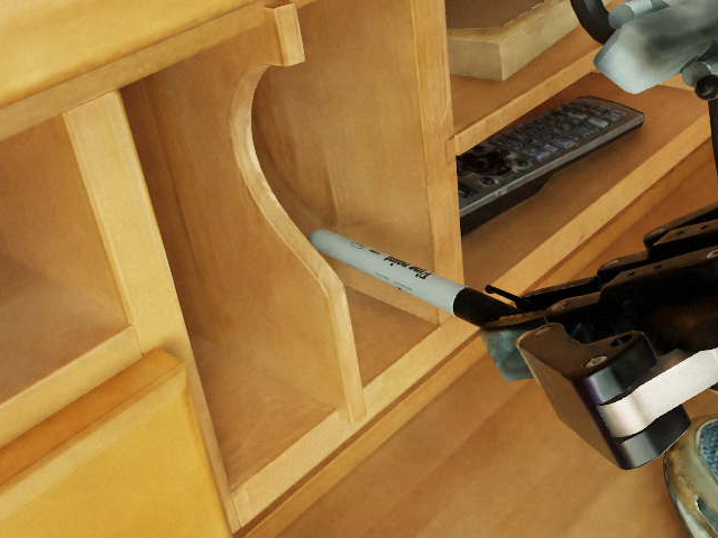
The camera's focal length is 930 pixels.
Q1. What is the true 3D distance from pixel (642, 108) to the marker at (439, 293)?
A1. Approximately 0.276 meters

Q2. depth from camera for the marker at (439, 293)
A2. Approximately 0.348 meters

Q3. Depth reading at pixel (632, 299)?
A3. Approximately 0.265 meters

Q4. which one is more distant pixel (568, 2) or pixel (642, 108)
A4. Pixel (642, 108)

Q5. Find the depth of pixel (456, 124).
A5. Approximately 0.380 meters

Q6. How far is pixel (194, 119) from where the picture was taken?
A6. Approximately 0.335 meters

